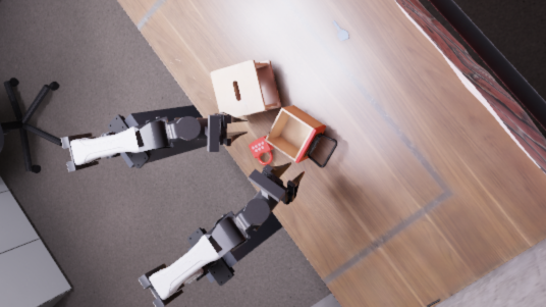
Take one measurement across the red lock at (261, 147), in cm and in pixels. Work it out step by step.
Physical size: about 8.5 cm
Opposite edges: (256, 139), (270, 162)
Size in pixels = sqrt((270 - 256)^2 + (162 - 139)^2) = 27 px
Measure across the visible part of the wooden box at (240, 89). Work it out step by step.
Physical size: about 18.1 cm
Opposite edges: (216, 95), (274, 81)
Size in pixels = sqrt((274 - 216)^2 + (95 - 81)^2) = 60 px
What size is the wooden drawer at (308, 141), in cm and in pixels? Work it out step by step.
Physical size: about 19.2 cm
Opposite edges: (275, 120), (331, 157)
Size in pixels = sqrt((331 - 275)^2 + (157 - 120)^2) = 67 px
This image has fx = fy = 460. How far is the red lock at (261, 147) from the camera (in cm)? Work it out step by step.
Distance = focal length * physical size / size in pixels = 460 * 8.5 / 27 = 144.8 cm
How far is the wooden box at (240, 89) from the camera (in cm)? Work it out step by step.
Distance = focal length * physical size / size in pixels = 460 * 18.1 / 60 = 138.8 cm
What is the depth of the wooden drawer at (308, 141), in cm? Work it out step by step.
Distance = focal length * physical size / size in pixels = 460 * 19.2 / 67 = 131.8 cm
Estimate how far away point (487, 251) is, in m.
1.232
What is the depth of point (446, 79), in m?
1.226
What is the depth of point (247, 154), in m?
1.473
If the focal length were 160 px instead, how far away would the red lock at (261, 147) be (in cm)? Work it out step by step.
Distance = focal length * physical size / size in pixels = 160 * 8.5 / 27 = 50.4 cm
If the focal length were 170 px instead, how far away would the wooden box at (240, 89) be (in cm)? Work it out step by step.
Distance = focal length * physical size / size in pixels = 170 * 18.1 / 60 = 51.3 cm
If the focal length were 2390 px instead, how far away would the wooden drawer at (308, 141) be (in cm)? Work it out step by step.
Distance = focal length * physical size / size in pixels = 2390 * 19.2 / 67 = 684.9 cm
